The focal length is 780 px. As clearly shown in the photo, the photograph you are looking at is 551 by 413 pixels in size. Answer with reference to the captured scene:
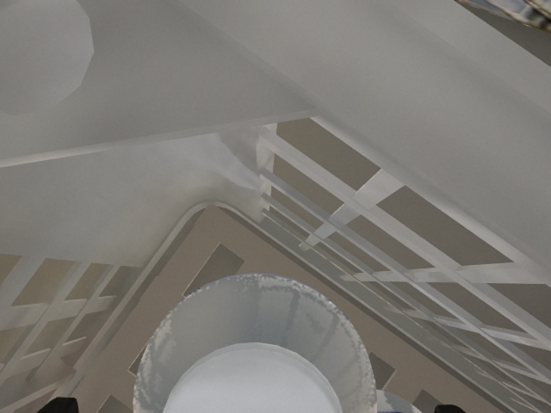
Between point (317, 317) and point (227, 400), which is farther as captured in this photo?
point (317, 317)

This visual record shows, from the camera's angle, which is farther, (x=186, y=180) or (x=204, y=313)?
(x=186, y=180)

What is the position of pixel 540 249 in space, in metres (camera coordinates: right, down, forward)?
(0.019, 0.003, 0.055)

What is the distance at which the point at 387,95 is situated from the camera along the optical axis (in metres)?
0.06

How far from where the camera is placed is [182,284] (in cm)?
28.4

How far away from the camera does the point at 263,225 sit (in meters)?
0.28

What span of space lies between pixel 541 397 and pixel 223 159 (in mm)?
96

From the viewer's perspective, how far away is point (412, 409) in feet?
0.81

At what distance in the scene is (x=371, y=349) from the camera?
28.3 centimetres

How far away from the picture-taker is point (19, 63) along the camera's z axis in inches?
3.45

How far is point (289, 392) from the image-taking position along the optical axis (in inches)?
4.73

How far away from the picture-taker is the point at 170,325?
15.8 centimetres

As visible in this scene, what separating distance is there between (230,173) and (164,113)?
0.12 metres

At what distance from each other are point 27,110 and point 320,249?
142mm

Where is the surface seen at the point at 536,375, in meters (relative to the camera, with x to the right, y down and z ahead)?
(0.052, 0.034, 0.157)

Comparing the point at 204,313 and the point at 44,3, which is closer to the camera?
the point at 44,3
